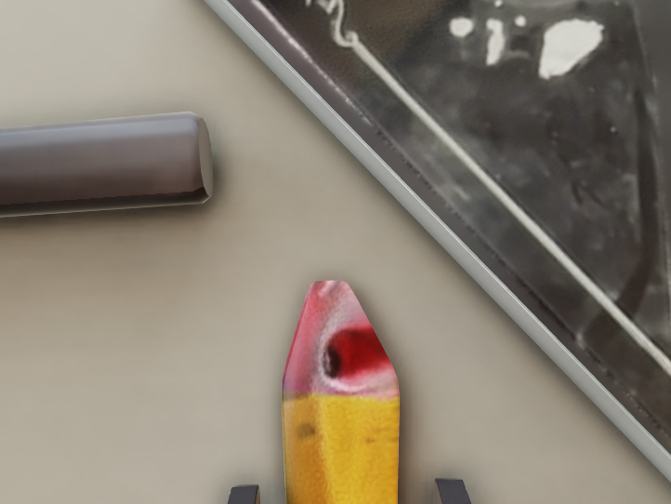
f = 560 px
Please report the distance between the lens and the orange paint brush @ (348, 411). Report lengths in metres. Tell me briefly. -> 0.174 metres or so.
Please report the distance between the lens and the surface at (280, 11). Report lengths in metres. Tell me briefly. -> 0.182 metres or so.
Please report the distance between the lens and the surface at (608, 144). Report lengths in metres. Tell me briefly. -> 0.175 metres or so.
